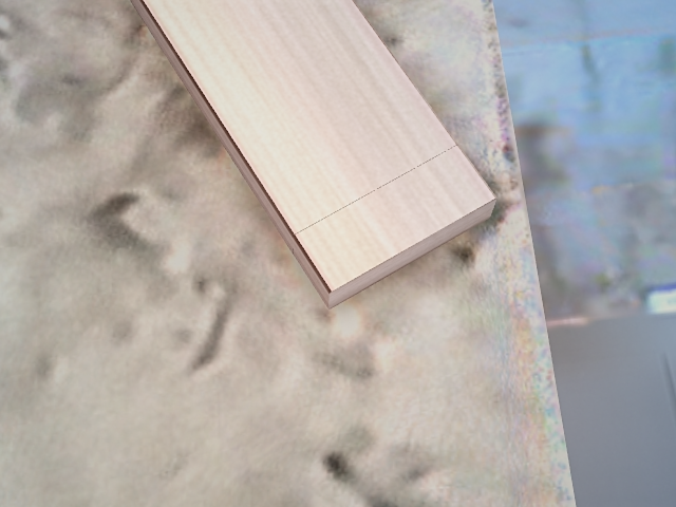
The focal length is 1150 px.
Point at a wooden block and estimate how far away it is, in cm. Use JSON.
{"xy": [362, 225], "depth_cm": 42.0}
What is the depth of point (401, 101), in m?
0.440
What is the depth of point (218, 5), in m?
0.454
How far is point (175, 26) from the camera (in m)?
0.450
